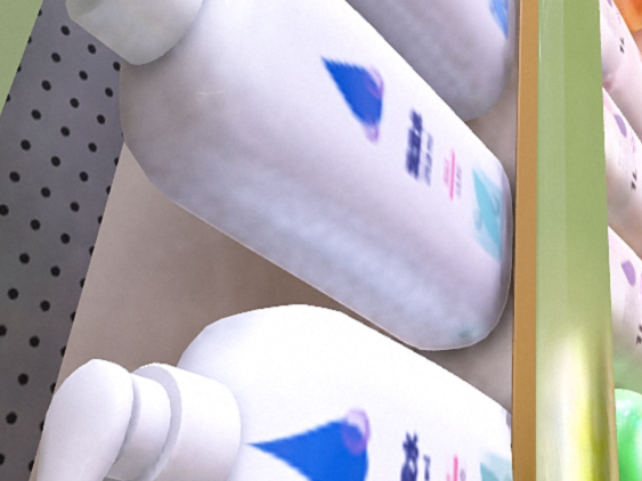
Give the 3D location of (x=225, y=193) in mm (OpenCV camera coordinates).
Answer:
(-29, -14, 228)

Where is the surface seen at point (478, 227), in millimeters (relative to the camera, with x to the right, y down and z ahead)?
(65, -5, 308)

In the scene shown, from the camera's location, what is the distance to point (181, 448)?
178 millimetres

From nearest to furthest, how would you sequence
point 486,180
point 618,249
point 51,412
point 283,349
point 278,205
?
point 51,412 < point 283,349 < point 278,205 < point 486,180 < point 618,249

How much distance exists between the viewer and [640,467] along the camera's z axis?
0.438 m

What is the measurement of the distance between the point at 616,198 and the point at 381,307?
0.299 metres

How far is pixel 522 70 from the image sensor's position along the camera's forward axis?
35.4 centimetres

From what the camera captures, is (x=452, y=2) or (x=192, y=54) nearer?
(x=192, y=54)

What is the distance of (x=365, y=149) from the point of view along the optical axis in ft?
0.815

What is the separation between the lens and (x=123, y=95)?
22.9cm

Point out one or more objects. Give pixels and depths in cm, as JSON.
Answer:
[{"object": "white pump bottle", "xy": [374, 229], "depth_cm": 25.7}]

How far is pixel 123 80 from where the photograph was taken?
0.753 ft

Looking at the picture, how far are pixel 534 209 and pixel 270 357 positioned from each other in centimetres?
17.4

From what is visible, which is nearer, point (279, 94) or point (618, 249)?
point (279, 94)

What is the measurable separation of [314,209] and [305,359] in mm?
54

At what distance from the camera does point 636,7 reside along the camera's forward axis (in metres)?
0.691

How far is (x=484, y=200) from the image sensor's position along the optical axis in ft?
1.040
